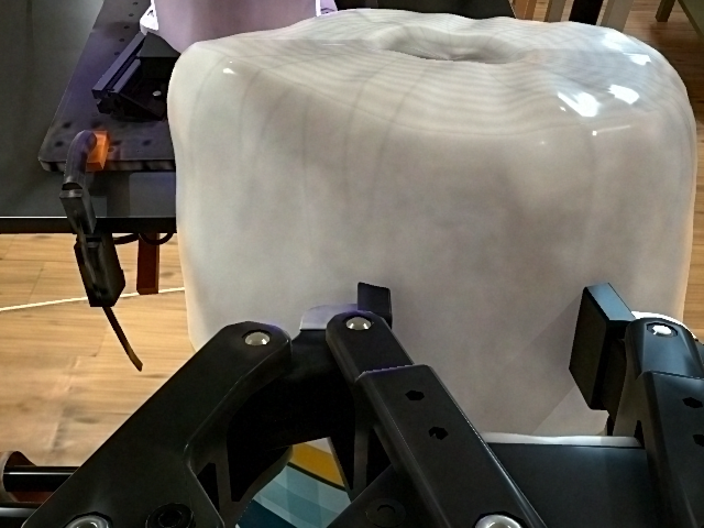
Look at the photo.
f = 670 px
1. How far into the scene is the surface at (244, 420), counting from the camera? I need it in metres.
0.121
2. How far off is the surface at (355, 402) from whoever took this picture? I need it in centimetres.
10.8
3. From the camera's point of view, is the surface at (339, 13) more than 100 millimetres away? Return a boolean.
True
